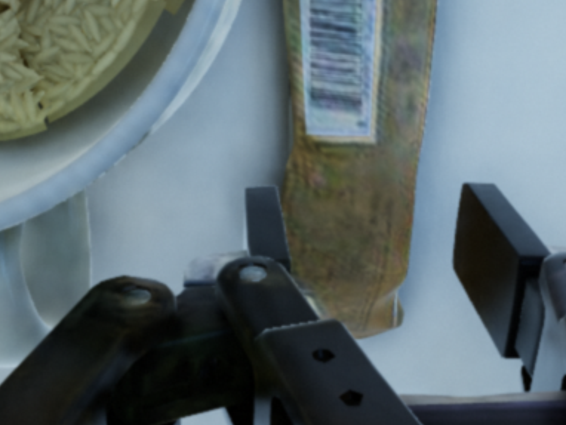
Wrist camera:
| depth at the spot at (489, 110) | 202 mm |
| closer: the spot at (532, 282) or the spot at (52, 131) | the spot at (532, 282) |
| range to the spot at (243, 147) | 204 mm |
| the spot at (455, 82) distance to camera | 201 mm |
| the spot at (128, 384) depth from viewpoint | 119 mm |
